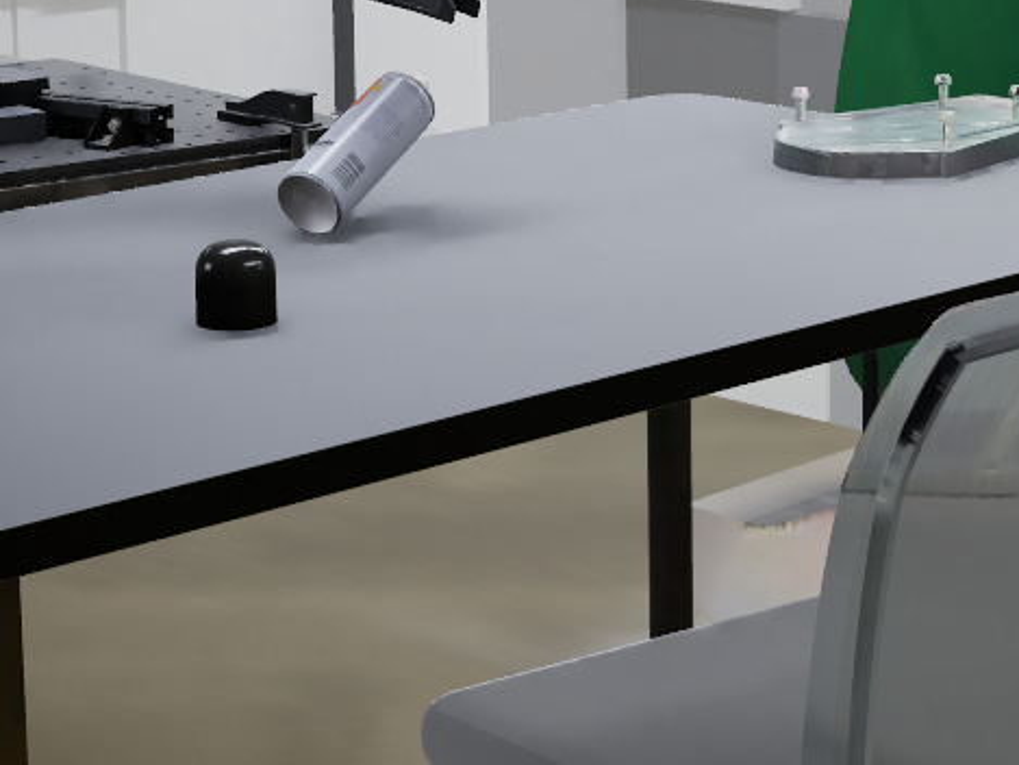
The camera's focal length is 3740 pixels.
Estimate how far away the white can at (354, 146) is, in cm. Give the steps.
Actual span ~ 5.2 cm
Opposite edges: (332, 125), (384, 174)
Span in pixels = sqrt((384 - 332)**2 + (174 - 125)**2) = 71 px
Distance from the camera = focal length * actual span / span in pixels = 3740 * 5.2 / 71 = 273.9 cm
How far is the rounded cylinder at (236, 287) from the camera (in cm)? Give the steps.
Actual span ~ 5.8 cm
Opposite edges: (236, 239), (236, 329)
Span in pixels = 329 - 239 = 90 px
Distance from the camera = focal length * actual span / span in pixels = 3740 * 5.8 / 90 = 241.0 cm
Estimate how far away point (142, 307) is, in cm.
246.4
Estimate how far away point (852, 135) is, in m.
2.941
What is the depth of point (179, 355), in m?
2.333
